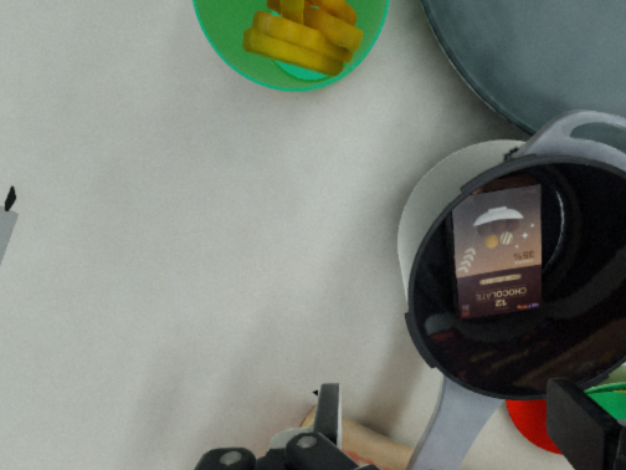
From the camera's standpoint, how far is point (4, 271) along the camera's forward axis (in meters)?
0.305

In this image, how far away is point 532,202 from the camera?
9.16 inches

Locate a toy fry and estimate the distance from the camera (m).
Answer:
(334, 0), 0.238 m

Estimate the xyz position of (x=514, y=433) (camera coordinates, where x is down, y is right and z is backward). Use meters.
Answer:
(0.134, 0.137, -0.291)

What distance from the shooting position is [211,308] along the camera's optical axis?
0.296 metres

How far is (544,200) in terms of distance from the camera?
0.252m

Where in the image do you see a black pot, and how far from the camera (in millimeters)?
[583,210], 244 millimeters

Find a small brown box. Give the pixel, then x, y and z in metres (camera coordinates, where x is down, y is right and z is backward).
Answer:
(476, 231), at (-0.001, 0.089, -0.240)

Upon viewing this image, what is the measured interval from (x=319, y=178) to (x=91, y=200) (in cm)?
13.7

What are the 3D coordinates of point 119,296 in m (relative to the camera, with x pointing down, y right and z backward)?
(0.040, -0.118, -0.301)

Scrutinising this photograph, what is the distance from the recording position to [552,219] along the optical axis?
0.837 feet

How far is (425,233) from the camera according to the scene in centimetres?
18.5

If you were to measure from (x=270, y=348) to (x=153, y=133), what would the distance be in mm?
147

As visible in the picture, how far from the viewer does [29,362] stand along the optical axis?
31.5cm

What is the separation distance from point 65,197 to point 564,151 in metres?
0.272

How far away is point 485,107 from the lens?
0.260 meters

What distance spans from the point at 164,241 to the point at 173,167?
4.6 cm
